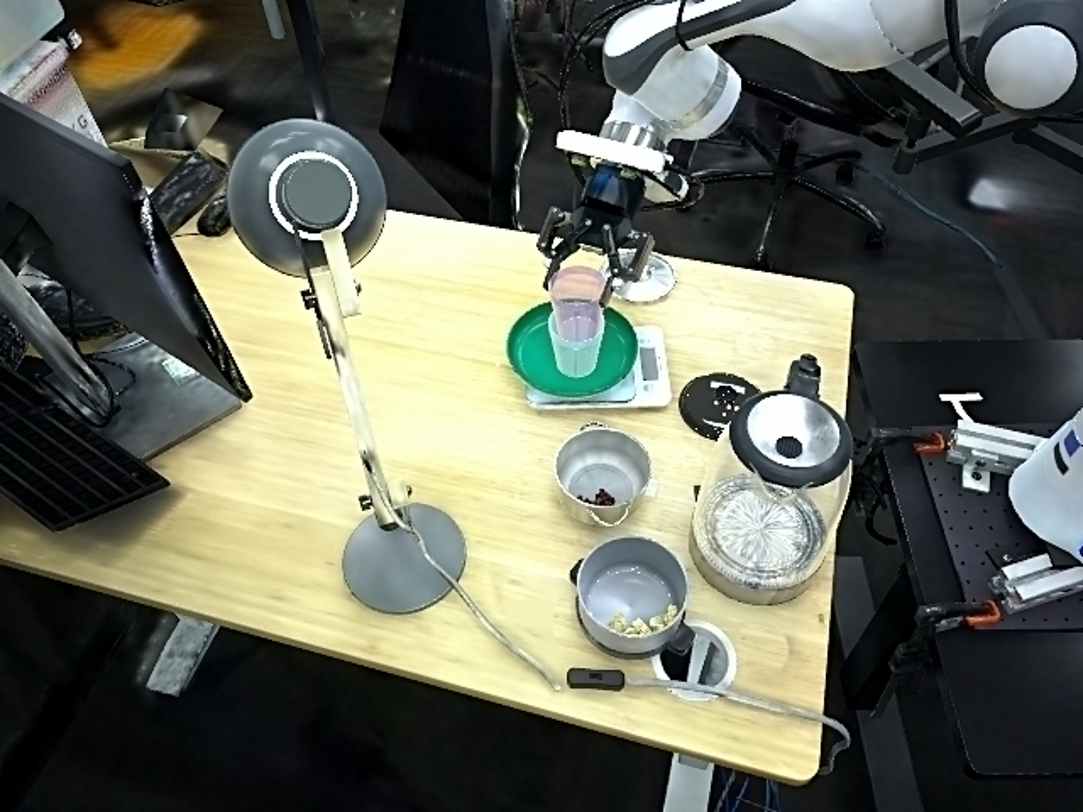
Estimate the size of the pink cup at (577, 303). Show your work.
Real size ≈ 9.7 cm
Edges: (577, 266), (577, 341)
Size in pixels = 341 − 266 = 75 px
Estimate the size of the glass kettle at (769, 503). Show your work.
Real size ≈ 28.5 cm
Edges: (737, 600), (817, 361)
Size in pixels = √((817 − 737)² + (600 − 361)²) = 252 px
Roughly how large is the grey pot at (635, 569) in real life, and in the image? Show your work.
Real size ≈ 13.6 cm
Edges: (623, 536), (638, 659)
Size in pixels = √((638 − 623)² + (659 − 536)²) = 124 px
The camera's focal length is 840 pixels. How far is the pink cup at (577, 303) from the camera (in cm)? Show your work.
Depth = focal length × real size ÷ size in pixels = 840 × 9.7 ÷ 75 = 108.6 cm
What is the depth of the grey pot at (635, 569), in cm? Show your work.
Depth = focal length × real size ÷ size in pixels = 840 × 13.6 ÷ 124 = 92.1 cm
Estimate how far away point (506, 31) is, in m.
1.61
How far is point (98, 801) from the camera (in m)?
1.60
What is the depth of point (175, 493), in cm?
108.9
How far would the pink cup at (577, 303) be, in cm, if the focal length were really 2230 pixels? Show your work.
Depth = focal length × real size ÷ size in pixels = 2230 × 9.7 ÷ 75 = 288.4 cm
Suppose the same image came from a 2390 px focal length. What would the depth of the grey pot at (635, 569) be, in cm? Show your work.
Depth = focal length × real size ÷ size in pixels = 2390 × 13.6 ÷ 124 = 262.1 cm
